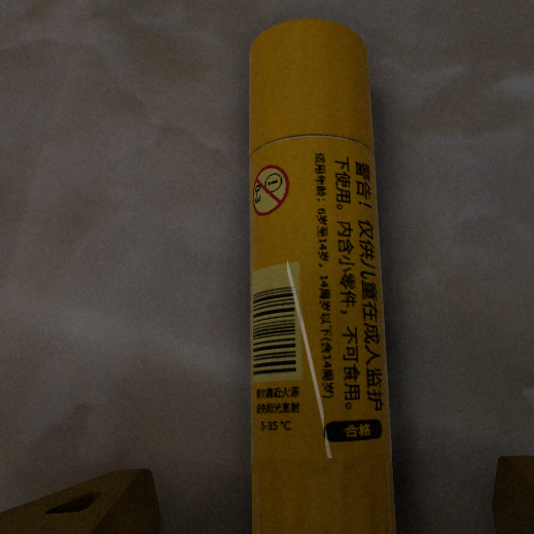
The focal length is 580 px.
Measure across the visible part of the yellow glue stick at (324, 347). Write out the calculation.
Physical span ≈ 2.4 cm
Edge pixels: (250, 349), (385, 347)
Apparent span = √((385 - 250)² + (349 - 347)²) = 135 px
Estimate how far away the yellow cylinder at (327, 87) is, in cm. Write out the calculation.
Physical span ≈ 2.4 cm
Edge pixels: (249, 91), (370, 86)
Apparent span = √((370 - 249)² + (91 - 86)²) = 121 px
Distance = focal length × physical span / apparent span = 580 × 2.4 / 121 = 11.5 cm
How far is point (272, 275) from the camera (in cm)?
10.1
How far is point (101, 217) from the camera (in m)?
0.128
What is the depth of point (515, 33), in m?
0.138
